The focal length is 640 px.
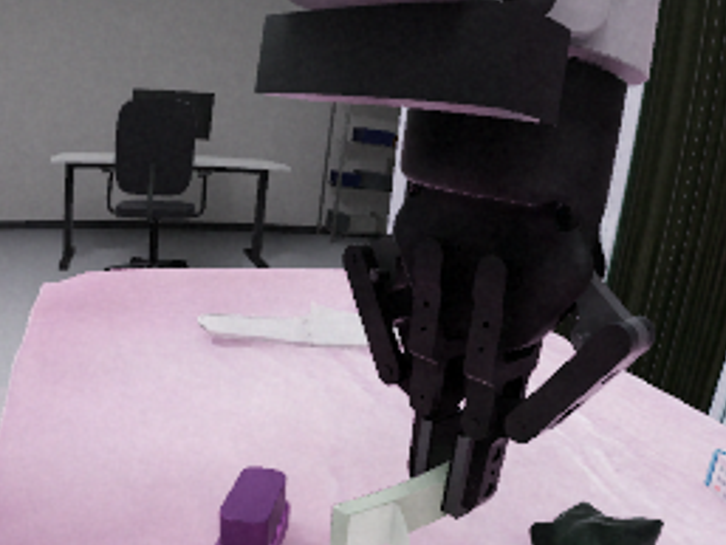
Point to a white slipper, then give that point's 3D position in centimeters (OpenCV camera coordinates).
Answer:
[320,331], at (-5.0, 6.9, 75.3)

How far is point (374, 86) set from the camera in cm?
16.1

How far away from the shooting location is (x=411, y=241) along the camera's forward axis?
24.2 cm

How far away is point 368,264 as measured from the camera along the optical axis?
259 mm

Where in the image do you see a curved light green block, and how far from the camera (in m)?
(411,498), 0.225 m

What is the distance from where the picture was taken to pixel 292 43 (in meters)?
0.182

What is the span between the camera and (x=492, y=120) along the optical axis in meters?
0.186

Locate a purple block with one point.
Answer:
(258, 487)

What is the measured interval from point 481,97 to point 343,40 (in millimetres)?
49

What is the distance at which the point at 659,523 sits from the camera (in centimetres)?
33.7

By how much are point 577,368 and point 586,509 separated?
22.3 centimetres

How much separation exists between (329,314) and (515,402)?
1.914 ft

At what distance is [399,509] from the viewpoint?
215 millimetres

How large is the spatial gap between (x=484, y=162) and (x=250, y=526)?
0.230 m

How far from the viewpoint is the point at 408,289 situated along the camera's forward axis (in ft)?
0.884

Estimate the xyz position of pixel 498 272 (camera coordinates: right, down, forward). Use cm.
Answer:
(4.4, 0.0, 20.6)

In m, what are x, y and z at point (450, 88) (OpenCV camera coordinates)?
(0.019, -0.043, 0.144)
